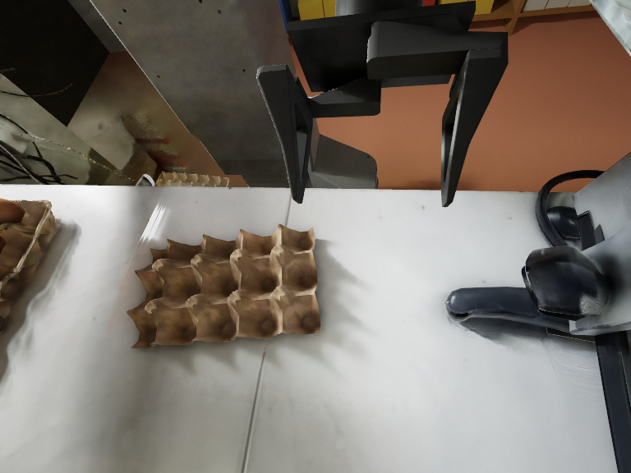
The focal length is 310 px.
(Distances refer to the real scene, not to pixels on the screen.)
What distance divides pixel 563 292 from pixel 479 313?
80 mm

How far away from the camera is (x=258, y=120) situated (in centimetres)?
50.8

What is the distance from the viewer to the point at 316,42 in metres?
0.19

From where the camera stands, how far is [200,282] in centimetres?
35.9

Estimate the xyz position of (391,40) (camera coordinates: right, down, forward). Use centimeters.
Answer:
(4.1, -10.7, 16.7)

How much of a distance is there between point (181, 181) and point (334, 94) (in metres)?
1.02

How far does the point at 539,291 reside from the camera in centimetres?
22.4

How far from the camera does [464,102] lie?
0.531 feet

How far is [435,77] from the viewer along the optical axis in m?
0.21

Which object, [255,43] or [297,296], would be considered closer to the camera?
[297,296]

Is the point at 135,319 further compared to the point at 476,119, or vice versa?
the point at 135,319

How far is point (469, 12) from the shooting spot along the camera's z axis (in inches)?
6.28

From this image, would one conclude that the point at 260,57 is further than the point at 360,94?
Yes

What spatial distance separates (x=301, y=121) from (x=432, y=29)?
93mm

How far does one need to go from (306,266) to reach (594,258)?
253mm

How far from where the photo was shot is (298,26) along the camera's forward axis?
0.18m

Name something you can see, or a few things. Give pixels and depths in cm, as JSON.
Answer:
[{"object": "large paper egg tray", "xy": [43, 218], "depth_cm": 42.4}, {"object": "small paper egg tray", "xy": [201, 277], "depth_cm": 34.9}]

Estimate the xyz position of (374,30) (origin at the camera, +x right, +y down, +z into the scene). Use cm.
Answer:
(3.2, -11.4, 16.9)
